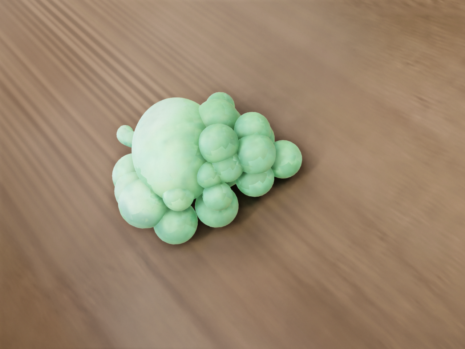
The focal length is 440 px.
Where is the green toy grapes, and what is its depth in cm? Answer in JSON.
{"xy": [205, 151], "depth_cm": 16.2}
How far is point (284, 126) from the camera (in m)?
0.193
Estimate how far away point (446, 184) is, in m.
0.163
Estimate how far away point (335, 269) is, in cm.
16.5
